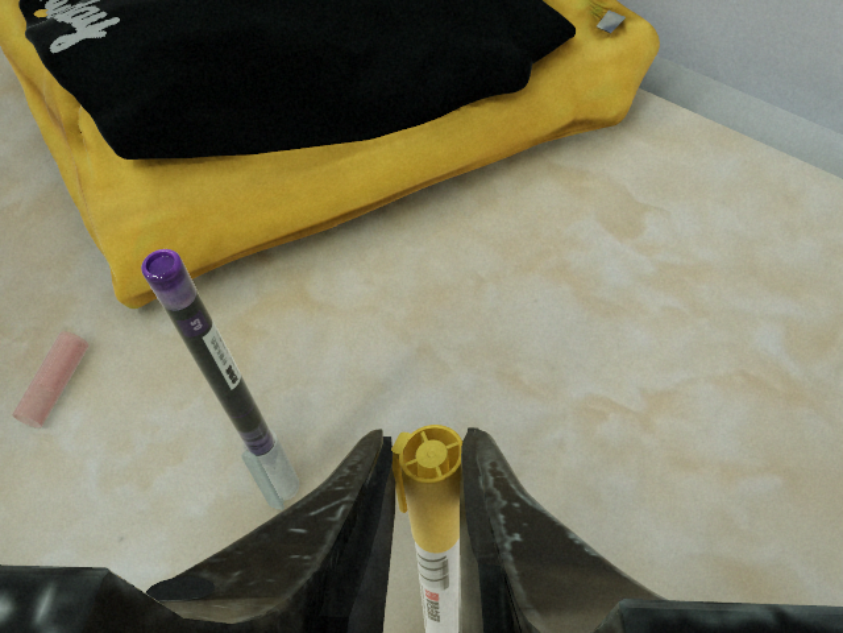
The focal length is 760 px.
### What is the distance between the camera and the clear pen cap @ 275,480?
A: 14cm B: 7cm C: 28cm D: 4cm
C: 28cm

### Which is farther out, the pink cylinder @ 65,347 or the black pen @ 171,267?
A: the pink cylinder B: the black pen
A: the pink cylinder

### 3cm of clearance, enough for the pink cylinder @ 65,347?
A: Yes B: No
A: Yes

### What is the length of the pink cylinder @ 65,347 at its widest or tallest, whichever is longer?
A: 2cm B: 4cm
B: 4cm

